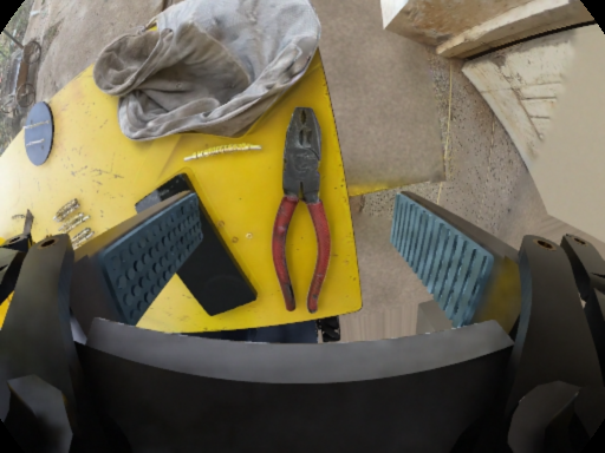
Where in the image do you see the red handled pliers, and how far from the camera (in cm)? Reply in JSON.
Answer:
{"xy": [296, 181], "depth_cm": 20.2}

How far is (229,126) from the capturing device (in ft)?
0.62

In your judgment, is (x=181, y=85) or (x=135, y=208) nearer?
(x=181, y=85)

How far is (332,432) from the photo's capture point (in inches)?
0.55

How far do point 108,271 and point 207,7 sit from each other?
7.95 inches

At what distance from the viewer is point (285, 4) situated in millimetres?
135

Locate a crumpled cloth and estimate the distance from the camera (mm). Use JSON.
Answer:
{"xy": [218, 60], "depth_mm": 159}

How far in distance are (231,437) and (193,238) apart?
9.1 centimetres

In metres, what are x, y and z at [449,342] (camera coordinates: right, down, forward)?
(0.016, 0.013, 0.022)

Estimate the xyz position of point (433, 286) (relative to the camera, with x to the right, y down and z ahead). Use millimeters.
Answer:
(40, 18, 66)

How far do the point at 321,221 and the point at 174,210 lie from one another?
0.484ft

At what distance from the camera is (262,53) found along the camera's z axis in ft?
0.52

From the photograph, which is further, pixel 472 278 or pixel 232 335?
pixel 232 335

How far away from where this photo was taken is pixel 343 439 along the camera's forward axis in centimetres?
1.3

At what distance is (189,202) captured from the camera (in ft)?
0.30

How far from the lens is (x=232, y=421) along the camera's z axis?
0.01 metres

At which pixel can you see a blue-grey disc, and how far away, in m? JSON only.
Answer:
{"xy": [40, 149], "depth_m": 0.181}

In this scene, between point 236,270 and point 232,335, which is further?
point 232,335

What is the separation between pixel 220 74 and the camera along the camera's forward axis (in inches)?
6.71

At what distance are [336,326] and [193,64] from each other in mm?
772
